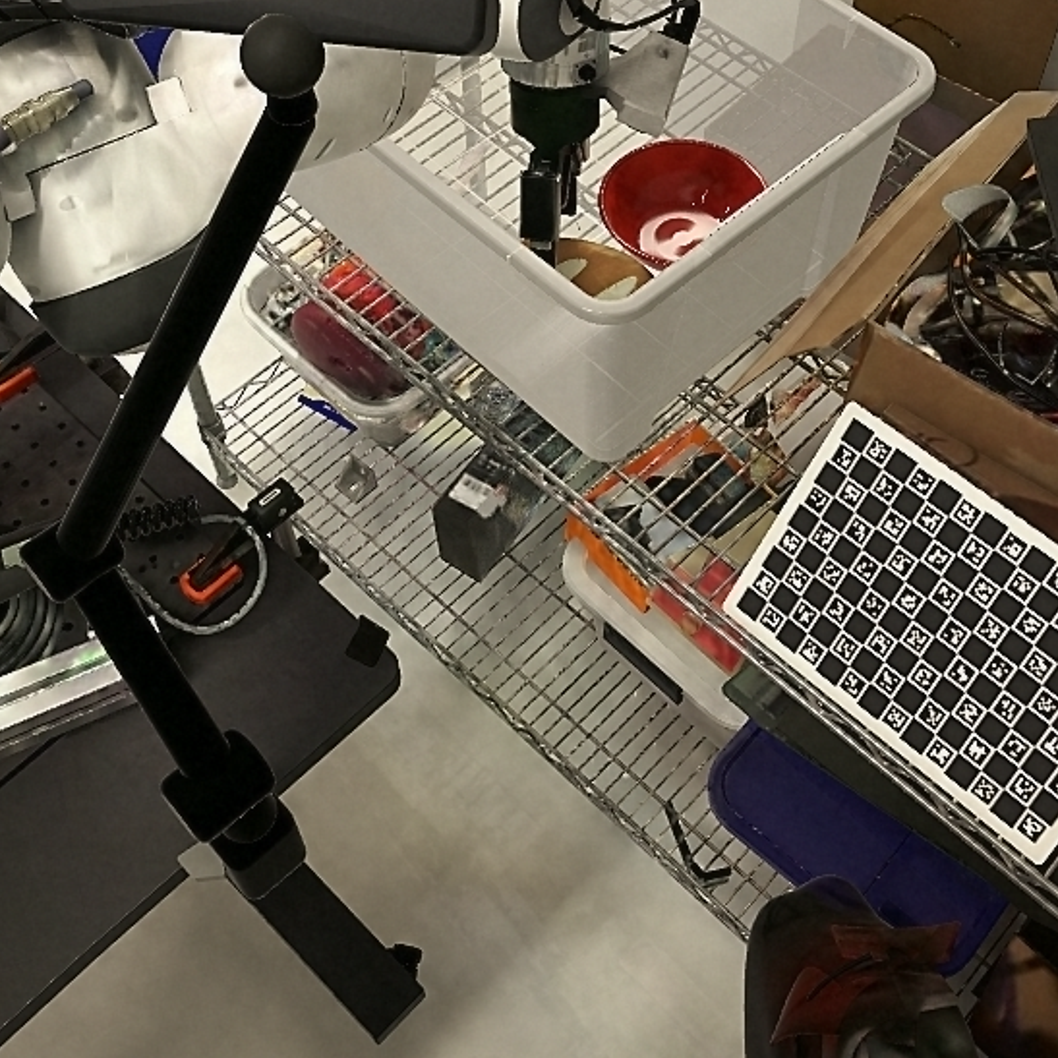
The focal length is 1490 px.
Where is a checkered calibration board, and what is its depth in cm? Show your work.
Pixel: (1006, 629)
Edges: (872, 731), (1027, 524)
Apparent size = sqrt((1027 - 872)^2 + (731 - 524)^2) = 259 px
Real size: about 19.8 cm
Depth = focal length * real size / apparent size = 1490 * 19.8 / 259 = 113.9 cm
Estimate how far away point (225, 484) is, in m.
2.061
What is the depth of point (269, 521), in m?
1.134
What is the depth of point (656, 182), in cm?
142.2
